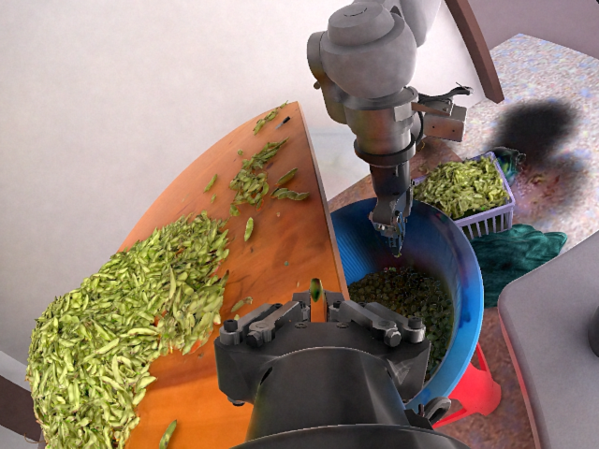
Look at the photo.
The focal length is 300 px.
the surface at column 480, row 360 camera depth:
59.0 centimeters
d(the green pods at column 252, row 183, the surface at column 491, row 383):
72.8 centimeters
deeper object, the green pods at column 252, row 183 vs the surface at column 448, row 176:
The surface at column 448, row 176
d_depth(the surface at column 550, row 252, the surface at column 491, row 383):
16.5 centimeters
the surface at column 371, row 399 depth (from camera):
6.1 centimeters
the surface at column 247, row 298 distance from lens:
31.9 centimeters
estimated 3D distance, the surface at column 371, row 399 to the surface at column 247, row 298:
27.1 centimeters
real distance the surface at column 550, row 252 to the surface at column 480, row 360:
46.3 centimeters
